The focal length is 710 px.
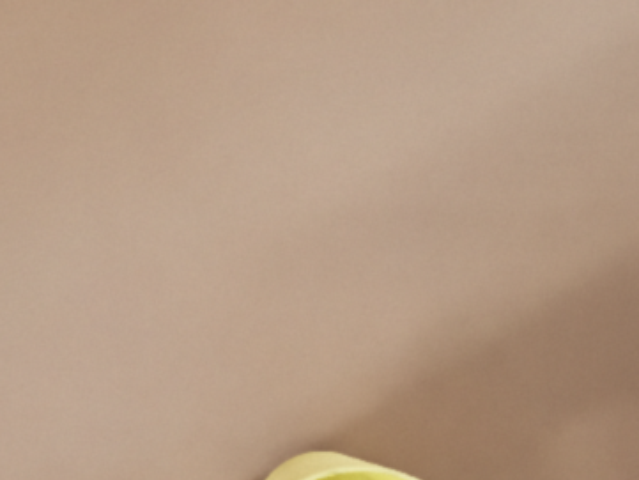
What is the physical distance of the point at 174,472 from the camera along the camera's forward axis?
0.277m

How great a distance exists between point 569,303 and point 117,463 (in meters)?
0.197

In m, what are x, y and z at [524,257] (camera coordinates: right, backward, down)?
(0.085, -0.307, 0.008)

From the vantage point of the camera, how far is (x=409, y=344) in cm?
29.6

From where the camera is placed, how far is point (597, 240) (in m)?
0.312

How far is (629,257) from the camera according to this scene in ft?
1.027

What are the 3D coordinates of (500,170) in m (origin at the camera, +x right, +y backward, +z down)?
(0.074, -0.310, -0.028)

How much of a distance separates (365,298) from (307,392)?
0.149 ft

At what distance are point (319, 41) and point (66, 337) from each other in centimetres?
16.1

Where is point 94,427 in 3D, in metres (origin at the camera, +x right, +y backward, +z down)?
(-0.091, -0.275, 0.076)

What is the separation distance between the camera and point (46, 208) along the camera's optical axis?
0.283 metres

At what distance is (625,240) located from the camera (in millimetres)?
314

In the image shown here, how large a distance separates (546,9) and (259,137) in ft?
0.438

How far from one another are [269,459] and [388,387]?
57mm

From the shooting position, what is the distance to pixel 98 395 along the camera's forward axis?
0.908 feet

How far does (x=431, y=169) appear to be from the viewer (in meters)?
0.306

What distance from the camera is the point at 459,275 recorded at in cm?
30.3
